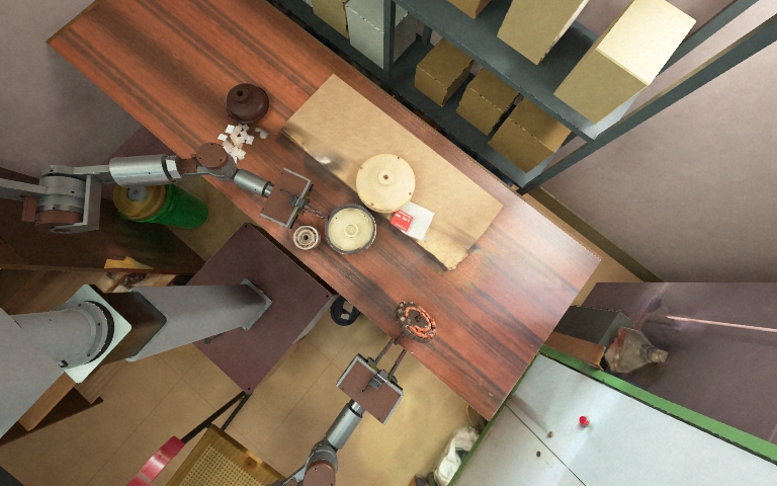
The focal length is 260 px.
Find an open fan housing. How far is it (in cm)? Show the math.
Location: (348, 231)
Opposite edges: (332, 247), (368, 211)
Apparent size = √((368 − 332)² + (247 − 211)²) = 51 px
Actual size ≈ 15.0 cm
Depth = focal length × actual size ÷ apparent size = 260 × 15.0 ÷ 51 = 76.5 cm
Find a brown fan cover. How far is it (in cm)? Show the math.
Location: (241, 97)
Opposite edges: (247, 83), (247, 123)
Apparent size = 123 − 83 = 40 px
Actual size ≈ 12.8 cm
Depth = focal length × actual size ÷ apparent size = 260 × 12.8 ÷ 40 = 83.2 cm
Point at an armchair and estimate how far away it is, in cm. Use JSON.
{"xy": [221, 463], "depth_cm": 97.8}
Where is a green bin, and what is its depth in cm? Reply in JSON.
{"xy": [189, 212], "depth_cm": 144.6}
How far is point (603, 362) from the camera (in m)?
1.165
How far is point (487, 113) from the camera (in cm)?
109.8
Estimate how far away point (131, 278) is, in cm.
120.0
